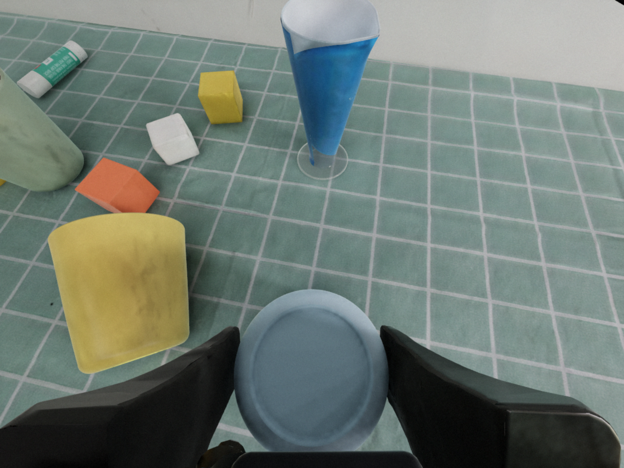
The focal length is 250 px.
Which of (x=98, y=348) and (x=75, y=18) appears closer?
(x=98, y=348)

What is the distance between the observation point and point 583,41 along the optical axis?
0.257 meters

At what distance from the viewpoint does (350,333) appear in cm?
9.2

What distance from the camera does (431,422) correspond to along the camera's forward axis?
6.3 centimetres

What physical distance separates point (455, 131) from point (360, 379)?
276 millimetres

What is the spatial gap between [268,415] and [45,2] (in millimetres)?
580

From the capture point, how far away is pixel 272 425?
0.264 feet

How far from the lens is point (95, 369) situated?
0.132m

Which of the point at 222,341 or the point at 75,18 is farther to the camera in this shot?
the point at 75,18

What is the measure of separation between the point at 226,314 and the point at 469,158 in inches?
10.74

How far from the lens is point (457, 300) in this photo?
19.5cm

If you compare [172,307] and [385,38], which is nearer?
[172,307]

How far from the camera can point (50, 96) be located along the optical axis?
0.289 meters

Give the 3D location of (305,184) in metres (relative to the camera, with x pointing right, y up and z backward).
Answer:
(-0.006, 0.047, -0.236)

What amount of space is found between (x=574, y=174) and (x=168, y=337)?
1.238ft

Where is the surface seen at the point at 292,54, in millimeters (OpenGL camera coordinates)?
(-11, 105, -143)

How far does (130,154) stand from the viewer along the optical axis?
0.254 m
